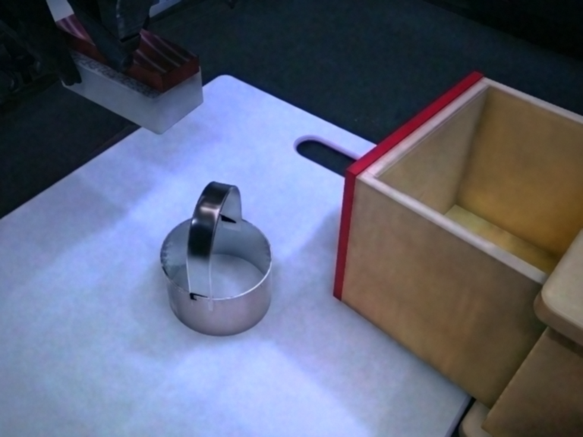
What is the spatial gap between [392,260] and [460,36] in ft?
1.119

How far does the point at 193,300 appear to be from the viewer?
279 millimetres

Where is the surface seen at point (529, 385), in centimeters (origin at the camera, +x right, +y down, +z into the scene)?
(9.4, 6.6, 23.0)

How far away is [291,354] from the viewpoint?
0.962 ft

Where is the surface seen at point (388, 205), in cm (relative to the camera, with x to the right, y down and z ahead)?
(4.1, -0.6, 24.7)

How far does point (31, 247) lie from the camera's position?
13.12 inches

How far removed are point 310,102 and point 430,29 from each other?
167 millimetres

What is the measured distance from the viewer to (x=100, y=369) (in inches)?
11.16

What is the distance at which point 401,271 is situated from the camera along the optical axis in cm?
26.4

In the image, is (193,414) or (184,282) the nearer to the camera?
(193,414)

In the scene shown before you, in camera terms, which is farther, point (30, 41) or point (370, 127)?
point (370, 127)

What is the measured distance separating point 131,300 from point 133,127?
0.158m

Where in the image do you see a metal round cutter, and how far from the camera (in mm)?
(180, 246), 316 mm

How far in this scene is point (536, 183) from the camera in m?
0.318

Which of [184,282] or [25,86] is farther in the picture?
[25,86]

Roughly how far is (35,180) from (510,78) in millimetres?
379

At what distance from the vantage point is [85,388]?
10.88 inches

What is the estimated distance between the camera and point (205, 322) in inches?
11.44
